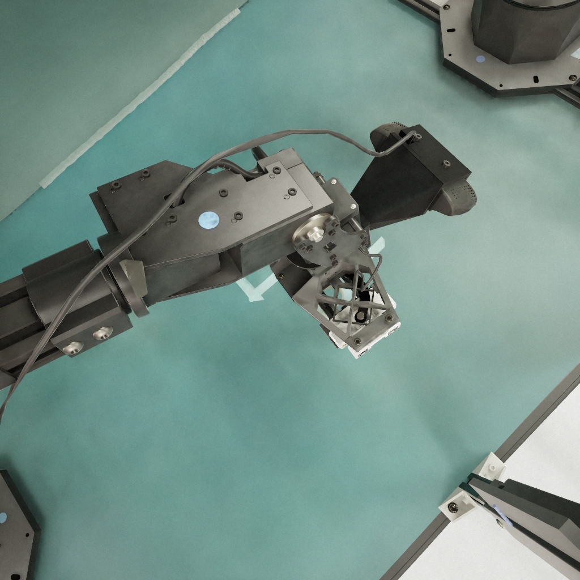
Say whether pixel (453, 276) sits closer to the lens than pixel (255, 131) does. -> Yes.
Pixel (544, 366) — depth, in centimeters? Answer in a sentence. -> The picture puts pixel (544, 366) at a depth of 46.4 cm.
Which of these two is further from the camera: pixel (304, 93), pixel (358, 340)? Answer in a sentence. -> Of pixel (304, 93) and pixel (358, 340), the more remote from the camera is pixel (304, 93).
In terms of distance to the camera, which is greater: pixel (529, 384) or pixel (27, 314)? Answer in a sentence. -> Comparing pixel (27, 314) and pixel (529, 384), the more distant object is pixel (529, 384).
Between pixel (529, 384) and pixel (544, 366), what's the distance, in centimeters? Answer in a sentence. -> As the crow flies, pixel (529, 384) to pixel (544, 366) is 2.5 cm.
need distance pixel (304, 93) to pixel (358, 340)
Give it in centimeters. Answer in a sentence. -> The actual distance between pixel (304, 93) and pixel (358, 340) is close to 42.4 cm.
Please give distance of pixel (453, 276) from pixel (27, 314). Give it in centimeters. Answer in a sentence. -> Taking depth into account, pixel (453, 276) and pixel (27, 314) are 43.3 cm apart.
